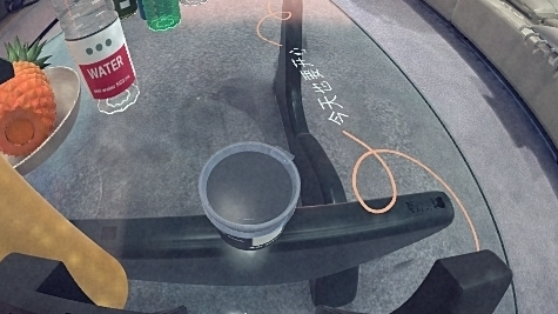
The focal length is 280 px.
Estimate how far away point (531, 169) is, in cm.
74.1
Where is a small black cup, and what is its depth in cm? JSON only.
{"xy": [254, 173], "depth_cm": 19.2}
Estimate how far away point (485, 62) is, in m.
1.169
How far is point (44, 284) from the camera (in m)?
0.043
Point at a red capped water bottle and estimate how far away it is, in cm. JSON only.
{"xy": [114, 84], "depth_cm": 27.4}
